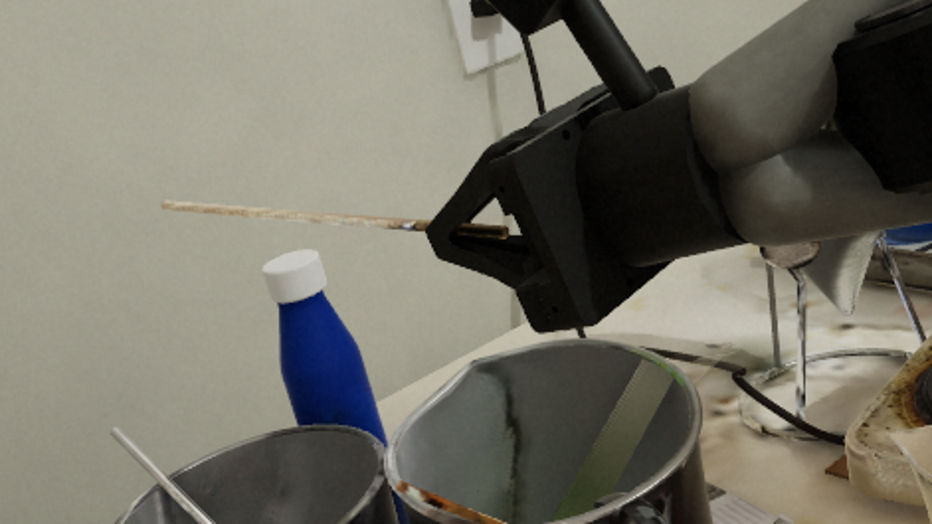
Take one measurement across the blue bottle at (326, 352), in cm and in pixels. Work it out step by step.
Real span ≈ 5.0 cm
Edges: (281, 368), (355, 343)
Span in pixels = √((355 - 281)² + (368 - 343)²) = 78 px
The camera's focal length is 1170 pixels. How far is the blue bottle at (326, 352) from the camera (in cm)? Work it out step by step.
Distance from the camera = focal length × real span / span in pixels = 1170 × 5.0 / 78 = 75.0 cm
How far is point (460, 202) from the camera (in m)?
0.46
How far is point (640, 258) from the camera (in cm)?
40.5
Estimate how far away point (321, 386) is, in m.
0.74
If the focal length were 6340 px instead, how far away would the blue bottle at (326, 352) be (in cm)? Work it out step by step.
Distance from the camera = focal length × real span / span in pixels = 6340 × 5.0 / 78 = 406.4 cm
